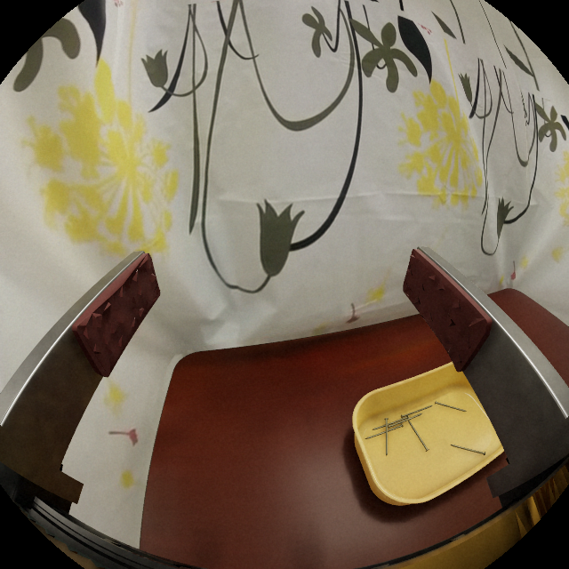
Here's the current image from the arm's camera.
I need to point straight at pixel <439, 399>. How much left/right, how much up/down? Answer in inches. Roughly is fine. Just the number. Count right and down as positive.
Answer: 10, 11
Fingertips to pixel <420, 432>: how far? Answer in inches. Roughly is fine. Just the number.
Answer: 13
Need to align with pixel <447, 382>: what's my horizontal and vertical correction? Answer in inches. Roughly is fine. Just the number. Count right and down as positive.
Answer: 10, 10
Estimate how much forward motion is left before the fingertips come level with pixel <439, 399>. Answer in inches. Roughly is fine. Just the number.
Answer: 4
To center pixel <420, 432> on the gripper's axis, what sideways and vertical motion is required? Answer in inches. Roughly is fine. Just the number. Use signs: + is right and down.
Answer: 8, 11
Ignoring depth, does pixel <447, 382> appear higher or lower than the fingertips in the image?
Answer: lower
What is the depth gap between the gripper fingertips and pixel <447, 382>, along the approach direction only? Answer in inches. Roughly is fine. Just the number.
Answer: 4
